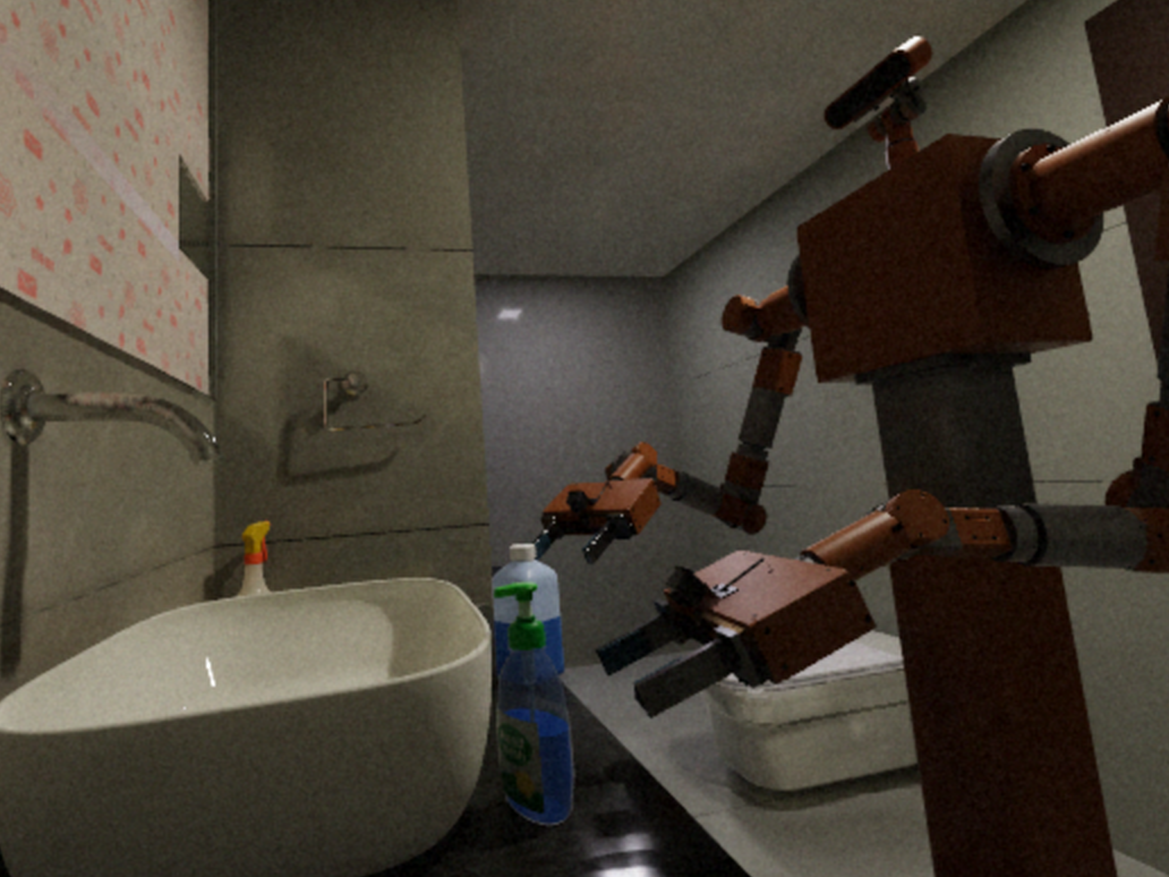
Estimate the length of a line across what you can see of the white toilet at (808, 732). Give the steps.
Actual size ≈ 28.7 cm
Endpoints: (805, 684), (813, 786)
Size in the image = √((813 − 805)² + (786 − 684)²) = 102 px
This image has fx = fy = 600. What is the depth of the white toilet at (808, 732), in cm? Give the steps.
Depth = focal length × actual size ÷ size in the image = 600 × 28.7 ÷ 102 = 168.8 cm
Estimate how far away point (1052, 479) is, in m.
1.630
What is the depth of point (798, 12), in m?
1.635
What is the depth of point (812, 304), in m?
0.956
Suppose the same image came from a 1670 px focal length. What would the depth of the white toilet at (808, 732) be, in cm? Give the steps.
Depth = focal length × actual size ÷ size in the image = 1670 × 28.7 ÷ 102 = 469.9 cm
